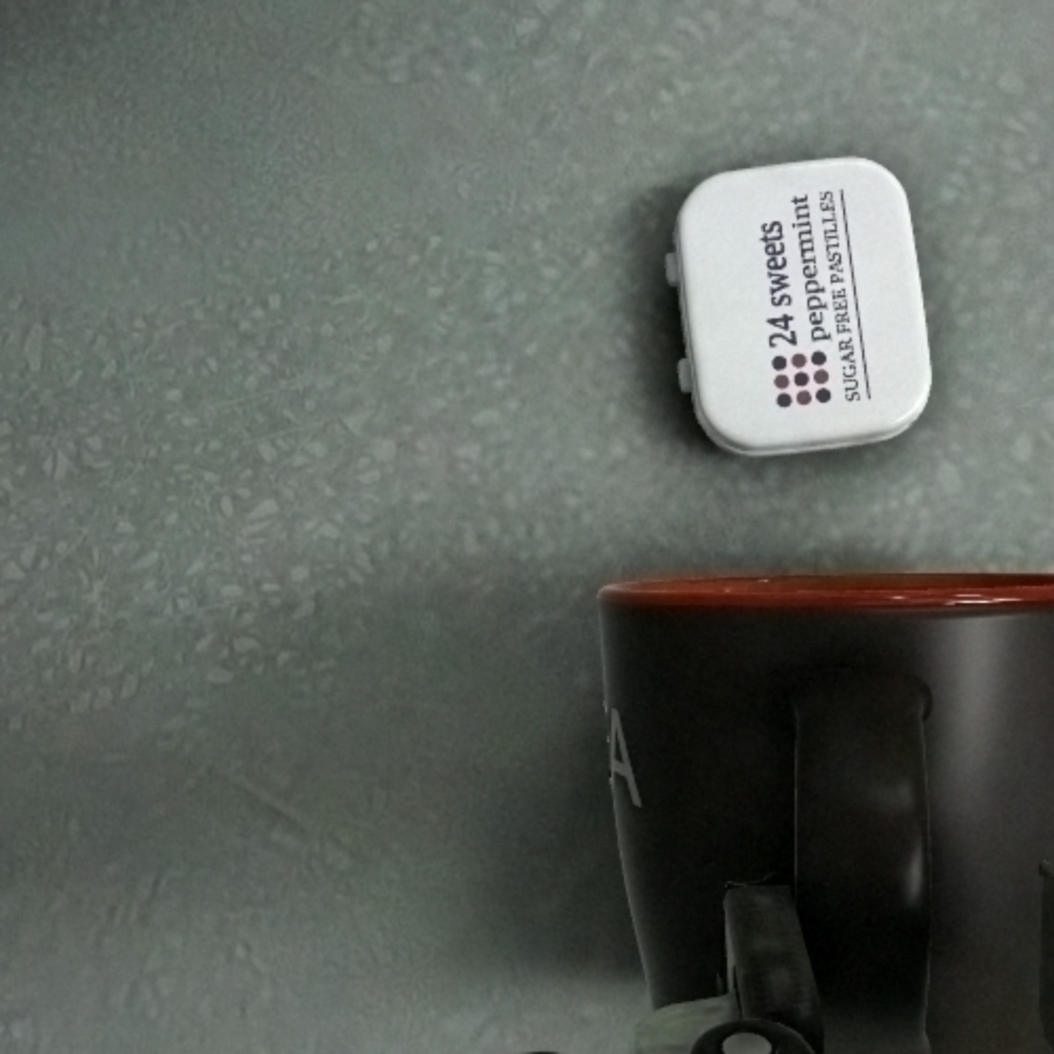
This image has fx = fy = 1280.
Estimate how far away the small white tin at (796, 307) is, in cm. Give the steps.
Real span ≈ 6.0 cm
Opposite edges: (779, 164), (814, 450)
Apparent span = sqrt((814 - 779)^2 + (450 - 164)^2) = 288 px
Depth = focal length * real span / apparent span = 1280 * 6.0 / 288 = 26.7 cm
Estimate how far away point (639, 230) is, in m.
0.280
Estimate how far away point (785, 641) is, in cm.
18.3
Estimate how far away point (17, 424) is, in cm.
28.1
